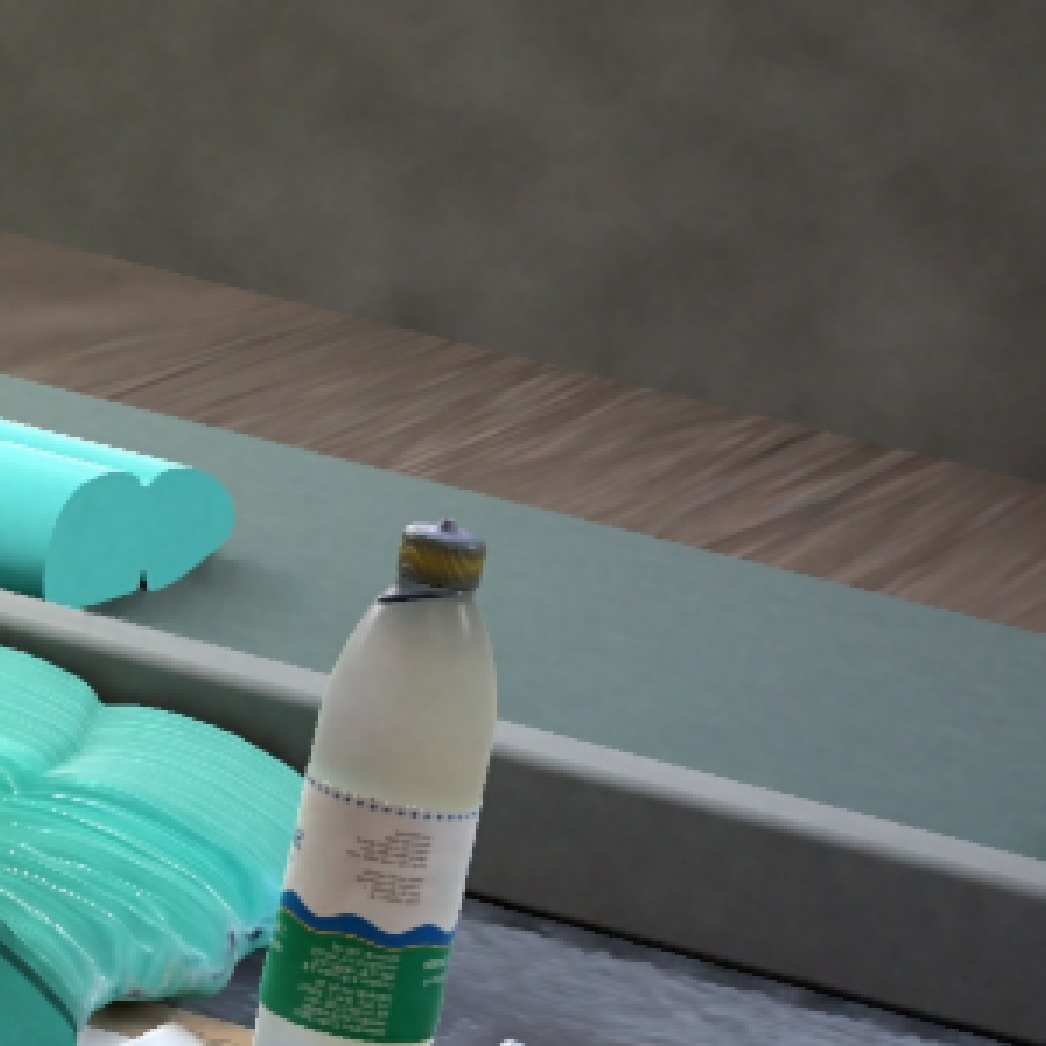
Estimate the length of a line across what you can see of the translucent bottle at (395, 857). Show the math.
Real size ≈ 6.4 cm
Opposite edges: (294, 838), (468, 872)
Apparent size = √((468 − 294)² + (872 − 838)²) = 177 px
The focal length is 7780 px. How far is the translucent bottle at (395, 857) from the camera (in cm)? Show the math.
Depth = focal length × real size ÷ apparent size = 7780 × 6.4 ÷ 177 = 281.3 cm
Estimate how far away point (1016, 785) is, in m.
3.556
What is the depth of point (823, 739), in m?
3.580
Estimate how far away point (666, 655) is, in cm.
369.2
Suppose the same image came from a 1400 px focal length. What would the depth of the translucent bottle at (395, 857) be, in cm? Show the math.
Depth = focal length × real size ÷ apparent size = 1400 × 6.4 ÷ 177 = 50.6 cm
